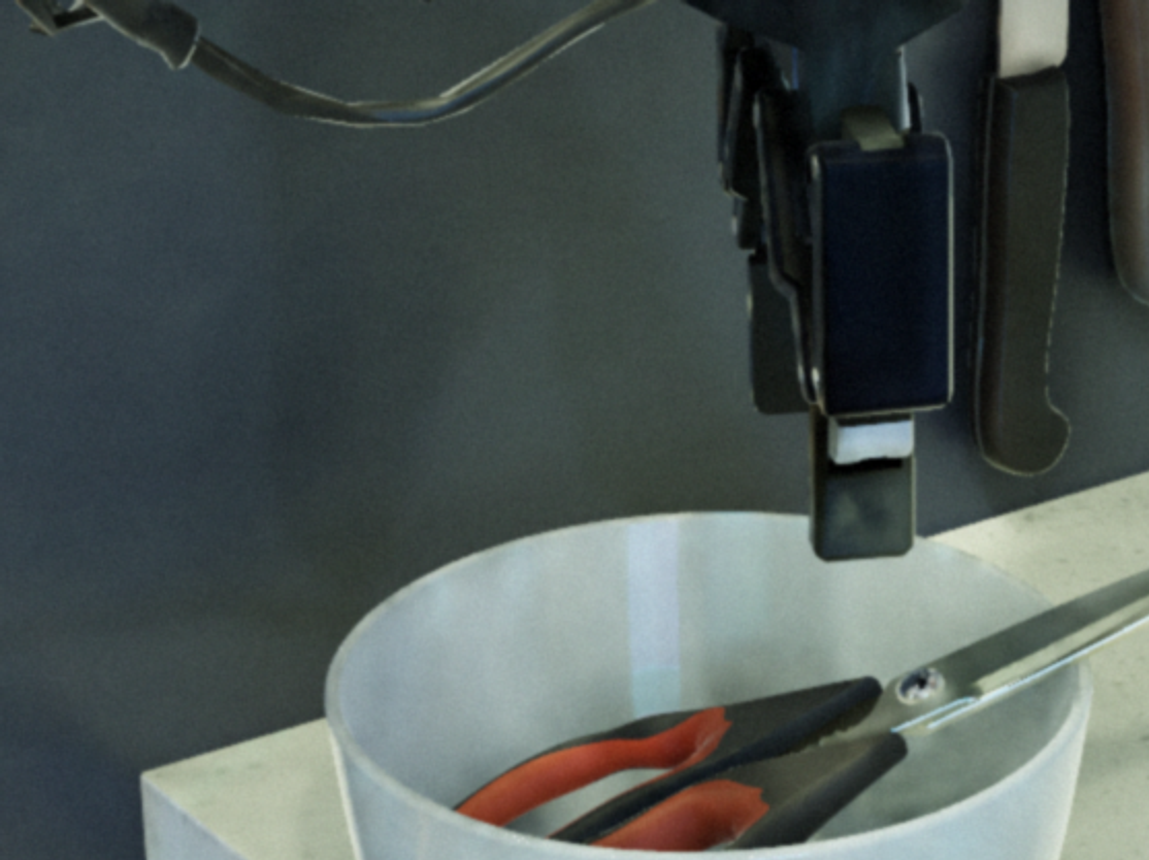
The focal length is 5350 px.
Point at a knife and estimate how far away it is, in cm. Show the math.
Position in the image: (1018, 128)
Edge pixels: (973, 237), (1062, 237)
Apparent size = 1062 − 973 = 89 px
Physical size ≈ 2.3 cm
Depth = focal length × physical size ÷ apparent size = 5350 × 2.3 ÷ 89 = 138.3 cm
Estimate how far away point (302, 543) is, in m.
1.33
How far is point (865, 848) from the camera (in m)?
1.15
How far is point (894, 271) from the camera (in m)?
1.10
